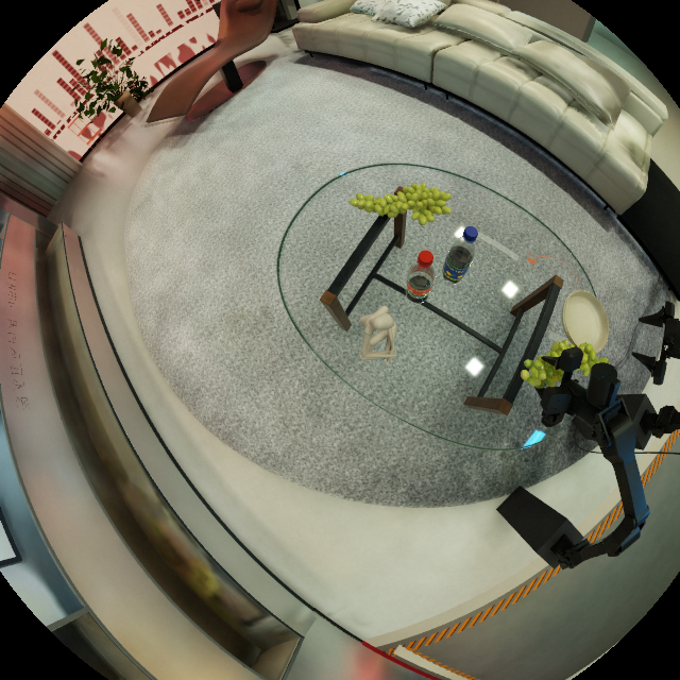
[request] Which is the closer of the two, the cream plate seen at (589,318) or the sofa seen at (544,109)?
[reply] cream plate
[request] Quick one: pixel (647,279) nearer the lens than the beige figure ornament seen at (385,323)? Write 1 for yes and 0 for no.
[reply] 0
[request] From the camera, how far is the clear bottle seen at (420,283) (m)? Number only.
[reply] 0.573
[request] what depth is pixel (166,377) at
Report lengths in m. Number only.
[reply] 1.250
